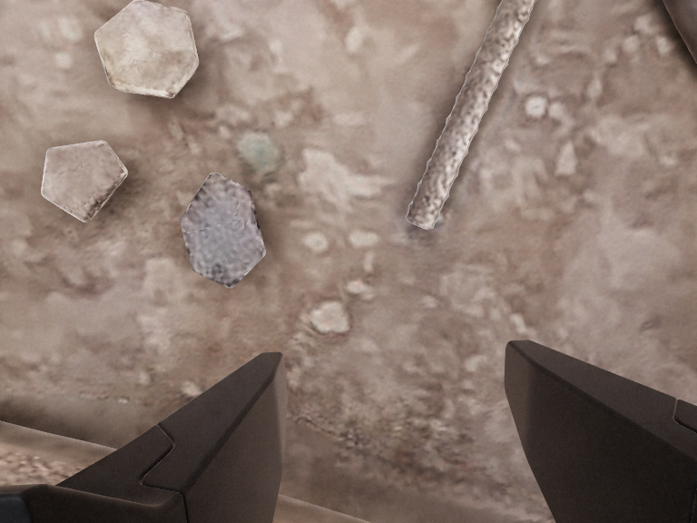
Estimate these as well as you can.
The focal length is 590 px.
Operator: Which is farther out, the blue grey stone seen at x=211, y=222 or pixel x=259, y=436?
Robot: The blue grey stone seen at x=211, y=222.
Operator: At what distance from the camera does pixel x=569, y=360 appear? Use centimetres. A rough figure will do.
Robot: 9 cm.
Operator: Depth of the pinkish beige stone seen at x=78, y=174 from the viewer? Use centimetres. A rough figure will do.
Robot: 16 cm.
Operator: Depth to pixel x=211, y=212, please. Use centimetres. A rough figure will do.
Robot: 17 cm.
Operator: Report the depth value at the tan stone seen at x=134, y=56. Use centimetres. A rough figure will do.
Robot: 16 cm.
Operator: Depth ordering question: pixel x=203, y=220 in front of pixel x=207, y=517 relative to the camera? Reply YES or NO.
Robot: NO.
Operator: Find the distance between pixel x=28, y=433 and the camera. Use centimetres. A rough figure will do.
Robot: 17 cm.
